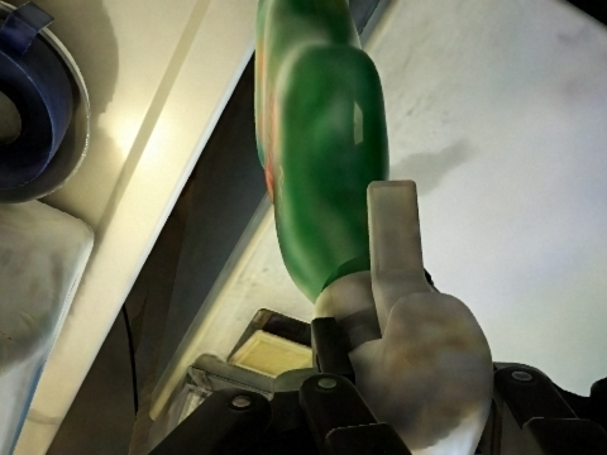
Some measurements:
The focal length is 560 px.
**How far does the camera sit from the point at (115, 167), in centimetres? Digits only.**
43.1

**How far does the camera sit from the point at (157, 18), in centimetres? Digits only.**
37.4

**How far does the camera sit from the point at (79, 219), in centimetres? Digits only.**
45.0

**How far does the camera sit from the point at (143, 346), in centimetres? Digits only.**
120.6

